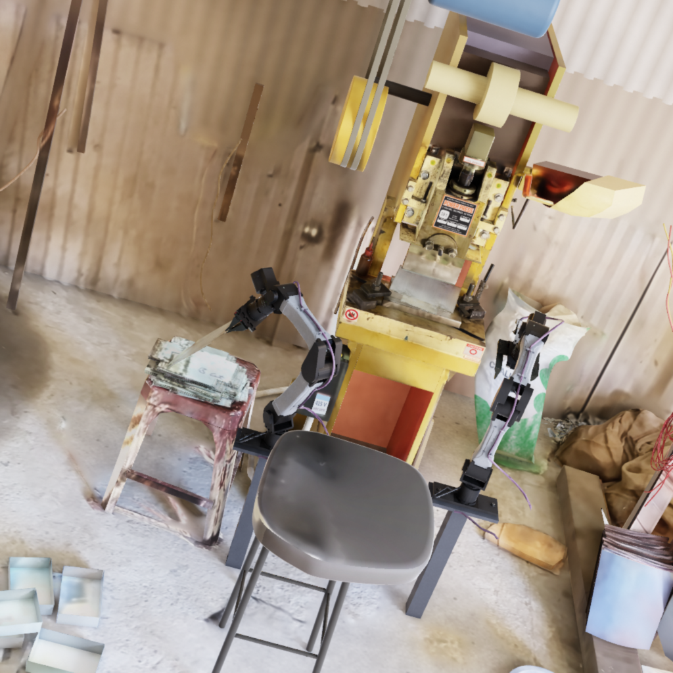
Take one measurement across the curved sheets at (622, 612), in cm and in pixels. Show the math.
True size ≈ 28.4 cm
Edge pixels: (612, 642), (639, 562)
Size in pixels = sqrt((639 - 612)^2 + (642 - 562)^2) = 84 px
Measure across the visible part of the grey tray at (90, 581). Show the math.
True size ≈ 12.5 cm
Edge pixels: (59, 594), (101, 599)
Size in pixels = sqrt((101 - 59)^2 + (599 - 594)^2) = 42 px
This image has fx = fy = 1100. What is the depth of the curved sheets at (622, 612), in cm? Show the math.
Depth = focal length * true size / size in pixels = 1100 * 28.4 / 84 = 371.9 cm
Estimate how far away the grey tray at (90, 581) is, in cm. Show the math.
Depth = focal length * true size / size in pixels = 1100 * 12.5 / 42 = 327.4 cm
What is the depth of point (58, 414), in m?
3.97
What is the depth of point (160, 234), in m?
4.54
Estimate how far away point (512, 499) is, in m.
4.32
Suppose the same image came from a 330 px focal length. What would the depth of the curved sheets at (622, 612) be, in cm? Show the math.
Depth = focal length * true size / size in pixels = 330 * 28.4 / 84 = 111.6 cm
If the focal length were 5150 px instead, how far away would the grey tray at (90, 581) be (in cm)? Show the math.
Depth = focal length * true size / size in pixels = 5150 * 12.5 / 42 = 1532.7 cm
